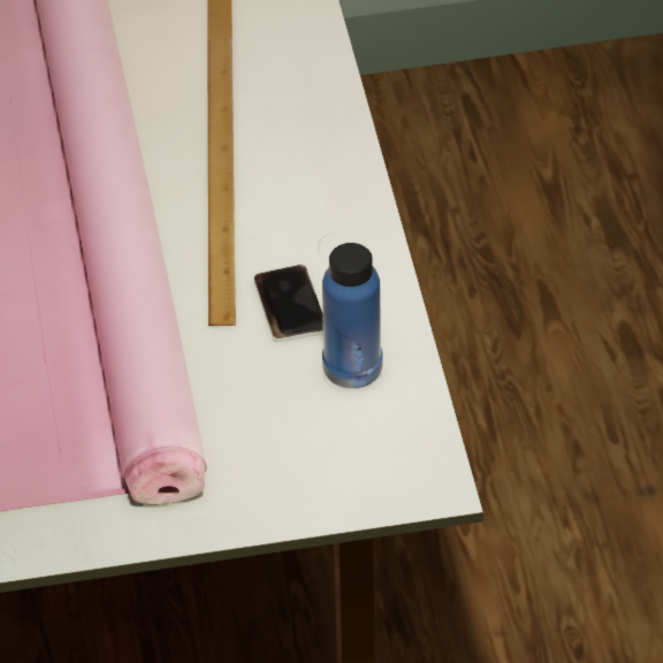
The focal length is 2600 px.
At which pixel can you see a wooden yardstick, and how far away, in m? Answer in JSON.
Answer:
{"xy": [216, 27], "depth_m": 4.690}

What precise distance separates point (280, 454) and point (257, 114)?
791 mm

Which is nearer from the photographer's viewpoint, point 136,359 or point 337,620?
point 136,359

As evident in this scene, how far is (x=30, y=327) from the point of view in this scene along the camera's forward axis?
4.17 meters

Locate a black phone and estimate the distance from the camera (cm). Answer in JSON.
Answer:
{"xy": [284, 287], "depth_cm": 421.6}

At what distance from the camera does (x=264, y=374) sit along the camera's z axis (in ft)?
13.44

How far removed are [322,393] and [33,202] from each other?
0.66 m

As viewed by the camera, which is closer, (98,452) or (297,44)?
(98,452)

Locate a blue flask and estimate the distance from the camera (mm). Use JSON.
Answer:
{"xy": [348, 368], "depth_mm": 4037}

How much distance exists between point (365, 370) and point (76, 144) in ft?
2.25

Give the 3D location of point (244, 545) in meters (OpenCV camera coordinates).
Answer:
(-0.129, 0.316, 3.855)

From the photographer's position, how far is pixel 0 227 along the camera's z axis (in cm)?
433.8

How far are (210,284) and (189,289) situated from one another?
3.5 centimetres

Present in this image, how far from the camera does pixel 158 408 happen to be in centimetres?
392.5

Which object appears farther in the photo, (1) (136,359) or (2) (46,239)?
(2) (46,239)

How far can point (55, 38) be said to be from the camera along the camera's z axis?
179.45 inches

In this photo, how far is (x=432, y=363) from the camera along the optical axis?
4.11 meters

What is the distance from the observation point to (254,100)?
4.55 metres

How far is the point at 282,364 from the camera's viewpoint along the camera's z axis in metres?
4.11

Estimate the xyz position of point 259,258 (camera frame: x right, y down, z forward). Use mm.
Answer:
(-118, -120, 4279)
